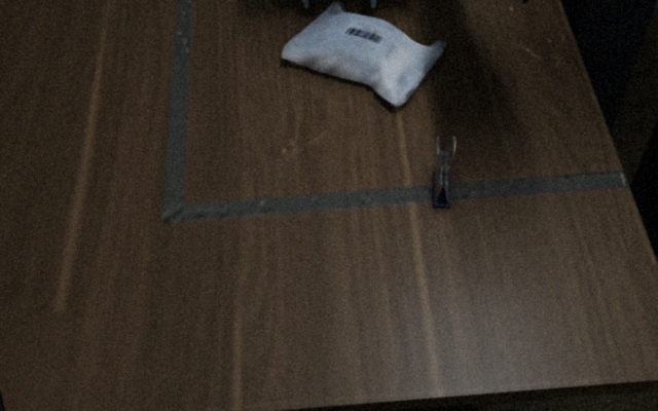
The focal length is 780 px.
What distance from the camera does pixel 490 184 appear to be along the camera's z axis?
31.43 inches

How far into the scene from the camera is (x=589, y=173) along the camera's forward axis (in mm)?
800

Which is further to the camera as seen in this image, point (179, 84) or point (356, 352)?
point (179, 84)

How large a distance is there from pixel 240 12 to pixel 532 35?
361 mm

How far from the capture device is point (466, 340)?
0.70 metres

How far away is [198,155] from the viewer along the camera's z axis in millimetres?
845

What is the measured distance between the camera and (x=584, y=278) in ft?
2.38

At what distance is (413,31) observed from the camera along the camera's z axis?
3.095ft

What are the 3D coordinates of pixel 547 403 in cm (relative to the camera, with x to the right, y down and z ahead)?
(45.1, 40.9, 160.6)

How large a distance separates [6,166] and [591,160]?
24.69 inches

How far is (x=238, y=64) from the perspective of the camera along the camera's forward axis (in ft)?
3.04

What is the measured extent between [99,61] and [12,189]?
0.20 m

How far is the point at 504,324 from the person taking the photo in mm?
703

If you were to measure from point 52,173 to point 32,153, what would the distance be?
0.136 feet

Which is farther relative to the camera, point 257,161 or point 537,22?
point 537,22

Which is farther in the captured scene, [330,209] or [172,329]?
[330,209]

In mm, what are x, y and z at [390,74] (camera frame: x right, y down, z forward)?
(69, -147, 872)
